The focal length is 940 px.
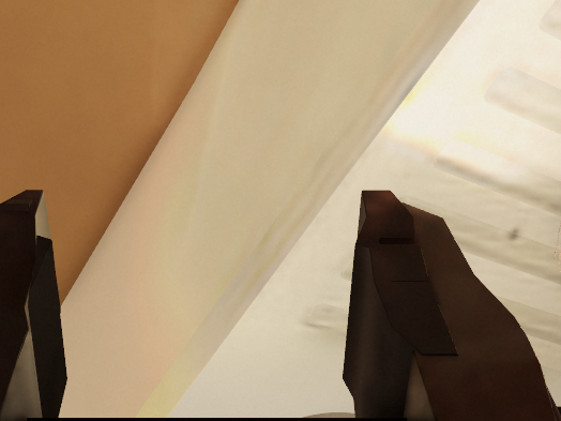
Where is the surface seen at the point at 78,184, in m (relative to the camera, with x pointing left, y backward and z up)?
(0.067, -0.312, 0.009)

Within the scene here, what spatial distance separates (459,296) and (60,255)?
0.234 m

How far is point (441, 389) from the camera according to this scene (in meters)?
0.102

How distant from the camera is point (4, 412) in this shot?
3.82 inches

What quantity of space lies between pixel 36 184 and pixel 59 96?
3.5 cm

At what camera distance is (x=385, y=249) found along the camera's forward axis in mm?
125

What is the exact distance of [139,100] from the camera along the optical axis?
0.969 feet

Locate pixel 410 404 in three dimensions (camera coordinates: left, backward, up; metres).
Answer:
(-0.015, -0.109, -0.022)

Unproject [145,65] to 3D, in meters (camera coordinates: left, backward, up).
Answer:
(0.042, -0.288, 0.045)

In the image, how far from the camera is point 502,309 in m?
0.116

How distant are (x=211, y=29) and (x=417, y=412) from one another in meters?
0.200

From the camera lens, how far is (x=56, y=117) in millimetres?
293

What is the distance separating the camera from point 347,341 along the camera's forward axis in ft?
0.448

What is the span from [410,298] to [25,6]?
0.188 meters

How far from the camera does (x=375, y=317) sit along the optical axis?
120 mm

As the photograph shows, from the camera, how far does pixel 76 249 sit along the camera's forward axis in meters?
0.330

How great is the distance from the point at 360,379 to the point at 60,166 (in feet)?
0.643
